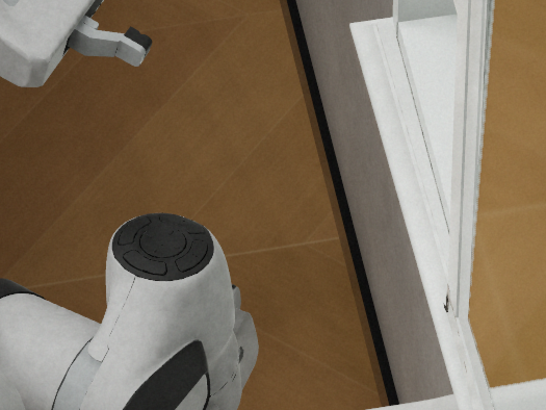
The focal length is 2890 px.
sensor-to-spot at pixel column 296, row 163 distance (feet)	12
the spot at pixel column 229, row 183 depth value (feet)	12
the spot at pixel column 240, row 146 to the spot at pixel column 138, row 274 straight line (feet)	6
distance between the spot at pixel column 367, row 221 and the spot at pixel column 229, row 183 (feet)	1
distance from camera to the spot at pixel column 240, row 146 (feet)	12
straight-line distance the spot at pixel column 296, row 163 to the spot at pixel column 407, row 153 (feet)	5
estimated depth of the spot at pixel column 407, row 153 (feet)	7
